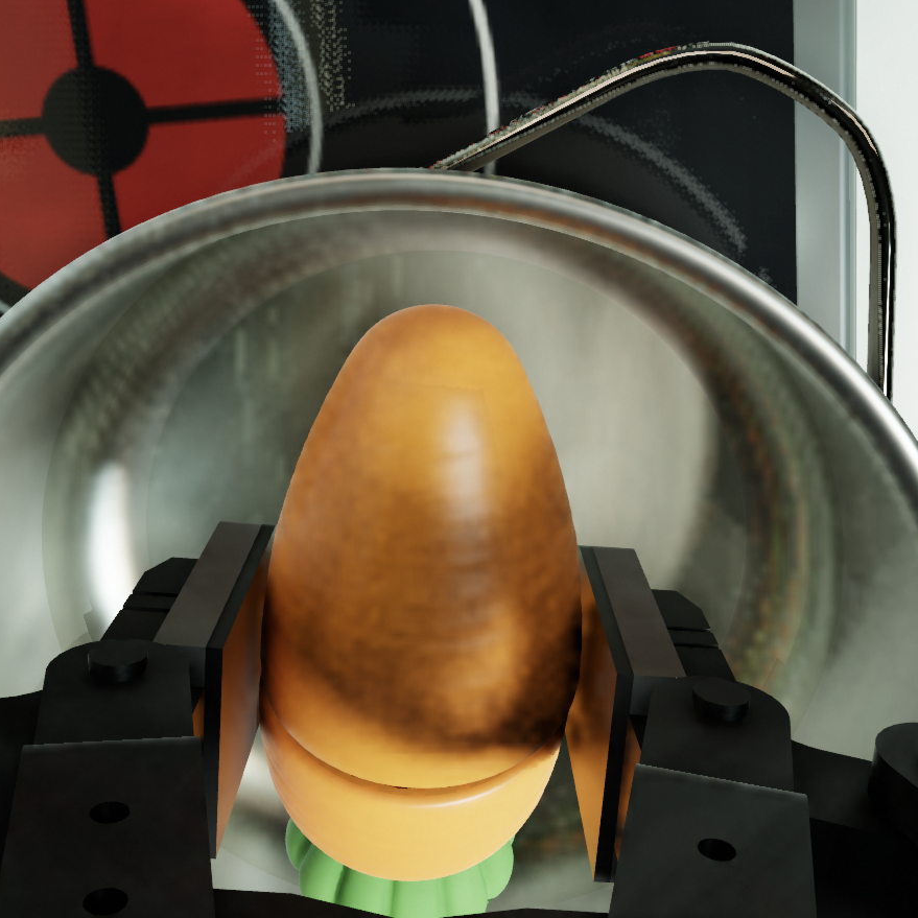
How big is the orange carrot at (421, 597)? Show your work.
Physical span ~ 5.0 cm
Opposite edges: (416, 788), (430, 304)
Span in pixels = sqrt((430 - 416)**2 + (788 - 304)**2) = 484 px
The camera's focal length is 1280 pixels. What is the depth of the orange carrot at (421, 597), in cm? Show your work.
Depth = focal length * physical span / span in pixels = 1280 * 5.0 / 484 = 13.2 cm
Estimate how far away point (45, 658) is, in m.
0.175
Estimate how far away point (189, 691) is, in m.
0.107
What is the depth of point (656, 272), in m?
0.169
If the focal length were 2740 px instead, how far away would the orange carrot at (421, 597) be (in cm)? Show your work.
Depth = focal length * physical span / span in pixels = 2740 * 5.0 / 484 = 28.3 cm
